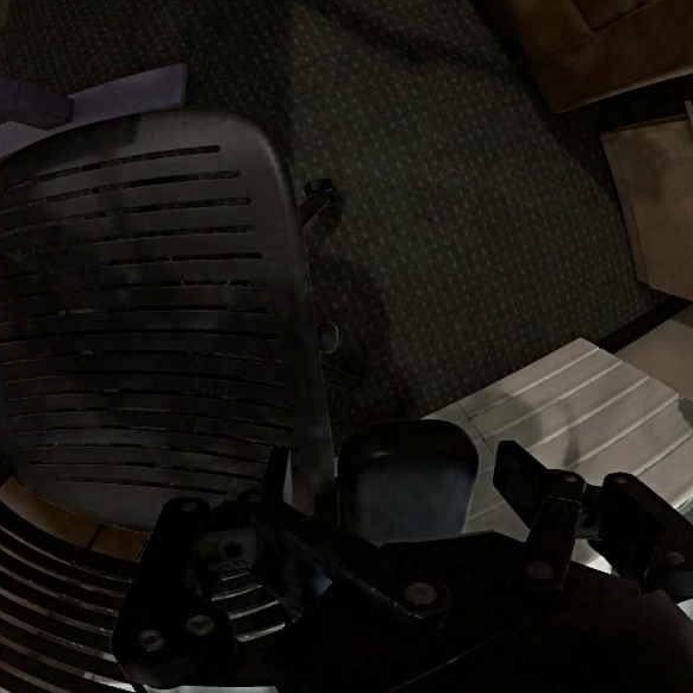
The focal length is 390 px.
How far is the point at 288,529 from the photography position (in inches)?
3.26

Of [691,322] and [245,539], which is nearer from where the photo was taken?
[245,539]

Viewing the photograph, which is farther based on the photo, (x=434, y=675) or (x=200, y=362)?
(x=200, y=362)

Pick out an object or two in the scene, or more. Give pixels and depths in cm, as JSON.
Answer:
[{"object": "black chair", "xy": [430, 459], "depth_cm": 13.4}]

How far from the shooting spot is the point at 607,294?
0.856 metres

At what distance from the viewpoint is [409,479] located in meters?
0.136

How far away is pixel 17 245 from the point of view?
0.322 metres

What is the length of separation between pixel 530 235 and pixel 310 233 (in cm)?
49.5

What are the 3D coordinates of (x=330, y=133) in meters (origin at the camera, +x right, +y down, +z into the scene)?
(-0.034, -0.437, 0.727)

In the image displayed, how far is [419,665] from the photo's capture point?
0.165 ft

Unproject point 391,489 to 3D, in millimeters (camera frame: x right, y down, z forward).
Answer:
(16, 53, 137)

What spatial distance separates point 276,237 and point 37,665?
47.5 centimetres

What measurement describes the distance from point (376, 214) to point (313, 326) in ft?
1.656

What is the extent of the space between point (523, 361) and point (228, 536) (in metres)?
0.929

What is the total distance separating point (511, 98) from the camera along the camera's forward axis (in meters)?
0.708

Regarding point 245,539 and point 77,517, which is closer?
point 245,539

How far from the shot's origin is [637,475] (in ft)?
1.274

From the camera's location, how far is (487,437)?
24.06 inches
